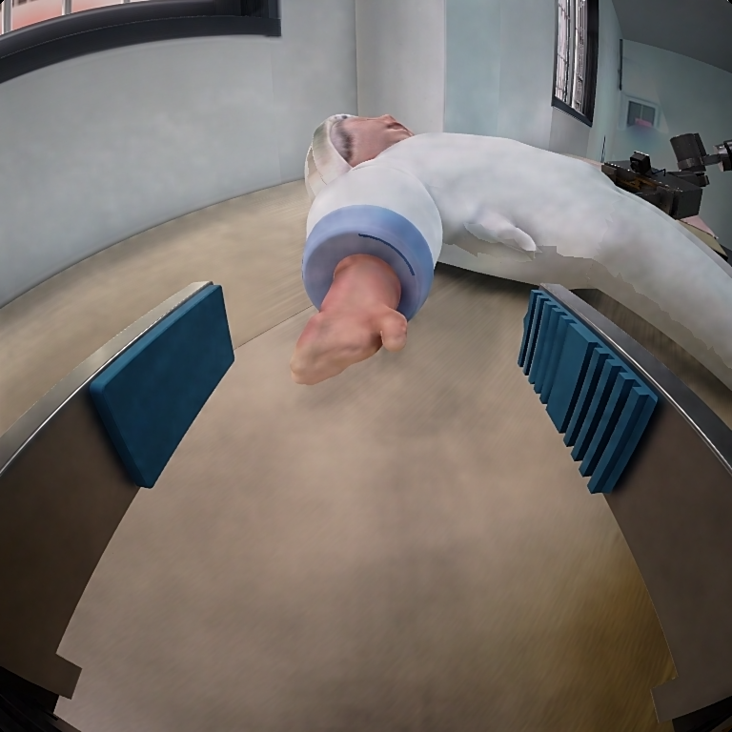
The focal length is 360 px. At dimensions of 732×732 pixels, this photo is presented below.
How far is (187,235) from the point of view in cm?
38.3

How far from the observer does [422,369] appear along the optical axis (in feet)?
0.601

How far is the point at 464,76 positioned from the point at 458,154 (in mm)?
524

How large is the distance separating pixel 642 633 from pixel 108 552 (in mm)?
205

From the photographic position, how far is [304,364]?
0.116 meters

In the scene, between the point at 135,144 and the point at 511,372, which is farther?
the point at 135,144

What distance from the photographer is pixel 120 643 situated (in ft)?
0.247

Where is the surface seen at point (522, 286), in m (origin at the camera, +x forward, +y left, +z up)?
(0.255, -0.123, 0.062)

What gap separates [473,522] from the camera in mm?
118

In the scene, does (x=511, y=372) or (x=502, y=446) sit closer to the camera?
(x=502, y=446)

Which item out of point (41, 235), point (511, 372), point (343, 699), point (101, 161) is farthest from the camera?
point (101, 161)

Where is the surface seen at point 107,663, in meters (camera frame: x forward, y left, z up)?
(0.068, 0.090, -0.104)

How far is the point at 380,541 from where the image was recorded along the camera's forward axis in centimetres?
11.4

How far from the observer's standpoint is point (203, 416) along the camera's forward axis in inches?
6.31

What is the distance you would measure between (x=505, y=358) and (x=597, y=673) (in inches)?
6.31

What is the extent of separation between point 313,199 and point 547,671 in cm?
37.0

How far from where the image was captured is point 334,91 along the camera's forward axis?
21.57 inches
